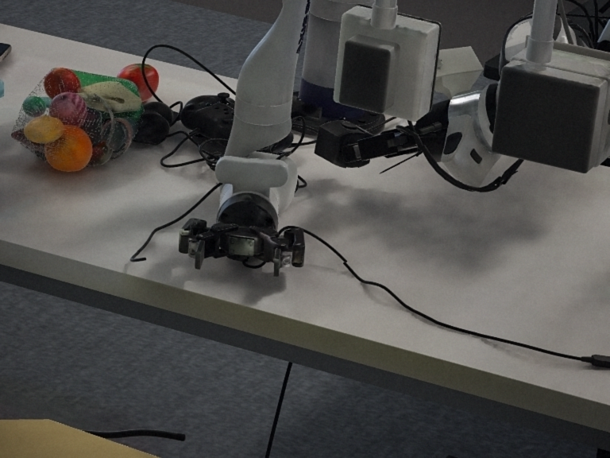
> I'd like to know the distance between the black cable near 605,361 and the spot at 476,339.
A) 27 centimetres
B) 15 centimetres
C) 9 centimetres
B) 15 centimetres
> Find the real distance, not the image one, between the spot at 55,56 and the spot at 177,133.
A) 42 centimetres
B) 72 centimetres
A) 42 centimetres
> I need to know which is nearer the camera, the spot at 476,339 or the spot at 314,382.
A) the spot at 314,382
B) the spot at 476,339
B) the spot at 476,339
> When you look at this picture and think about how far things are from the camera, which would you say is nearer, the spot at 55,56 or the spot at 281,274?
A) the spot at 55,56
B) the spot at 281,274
B) the spot at 281,274
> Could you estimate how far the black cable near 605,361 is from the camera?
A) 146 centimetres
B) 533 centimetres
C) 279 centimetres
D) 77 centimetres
C) 279 centimetres
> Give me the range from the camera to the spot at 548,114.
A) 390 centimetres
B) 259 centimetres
B) 259 centimetres
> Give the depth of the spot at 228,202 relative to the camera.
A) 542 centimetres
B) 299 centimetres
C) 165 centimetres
B) 299 centimetres
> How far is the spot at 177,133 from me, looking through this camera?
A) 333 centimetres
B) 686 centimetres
A) 333 centimetres
